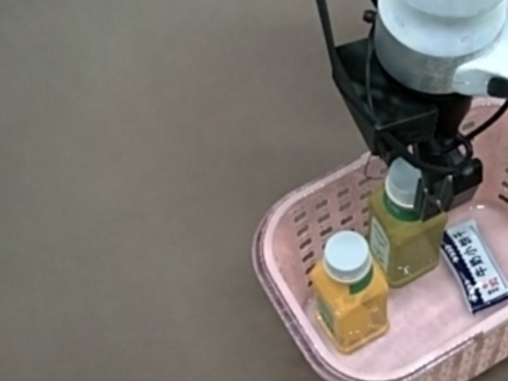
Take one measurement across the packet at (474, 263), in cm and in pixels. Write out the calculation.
True size: about 8.8 cm
Opposite edges: (456, 226), (495, 304)
Size in the image = sqrt((495 - 456)^2 + (304 - 226)^2) = 87 px
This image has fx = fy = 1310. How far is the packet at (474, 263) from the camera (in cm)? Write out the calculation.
Depth = focal length * true size / size in the image = 1310 * 8.8 / 87 = 132.5 cm
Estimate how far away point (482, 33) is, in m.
0.872
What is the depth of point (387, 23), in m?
0.880
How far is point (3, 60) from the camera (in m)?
1.412
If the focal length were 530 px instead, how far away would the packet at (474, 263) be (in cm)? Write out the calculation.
Depth = focal length * true size / size in the image = 530 * 8.8 / 87 = 53.6 cm
